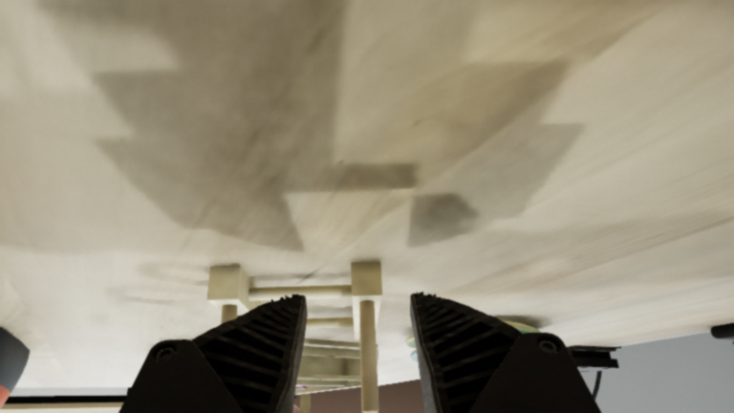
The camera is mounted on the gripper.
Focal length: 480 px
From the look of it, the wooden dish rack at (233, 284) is 22.3cm from the camera.
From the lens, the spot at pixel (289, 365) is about 15.8cm away.
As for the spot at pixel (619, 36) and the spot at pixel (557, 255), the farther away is the spot at pixel (557, 255).
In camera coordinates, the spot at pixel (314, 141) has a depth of 13.1cm.
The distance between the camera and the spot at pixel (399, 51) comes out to 10.0cm.
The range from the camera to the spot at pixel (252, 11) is 8.9cm.
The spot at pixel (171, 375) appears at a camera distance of 13.7cm.
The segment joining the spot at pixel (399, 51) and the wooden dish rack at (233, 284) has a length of 15.7cm.
